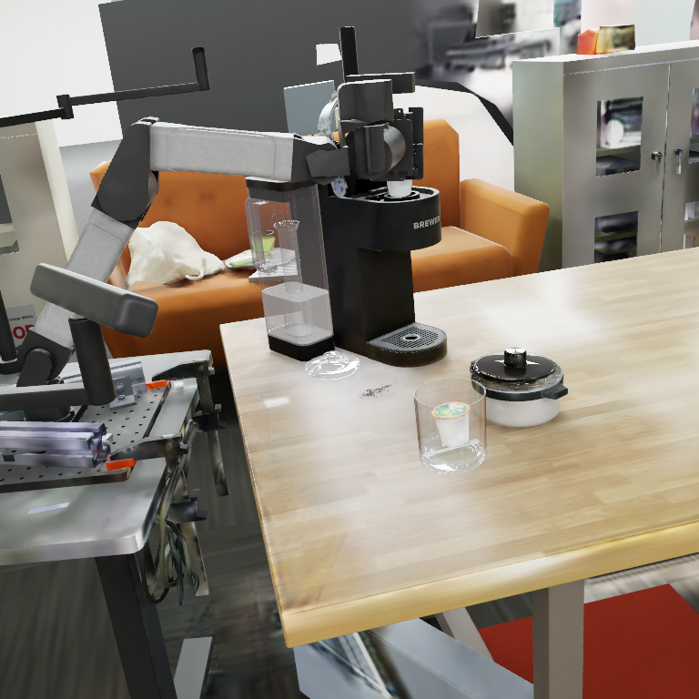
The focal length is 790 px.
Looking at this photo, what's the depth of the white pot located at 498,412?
1076 mm
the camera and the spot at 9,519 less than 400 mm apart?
no
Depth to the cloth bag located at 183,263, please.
3080 mm
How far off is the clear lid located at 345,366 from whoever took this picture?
1302 mm
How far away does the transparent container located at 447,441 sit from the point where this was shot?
960 mm
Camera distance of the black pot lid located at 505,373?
1069 mm
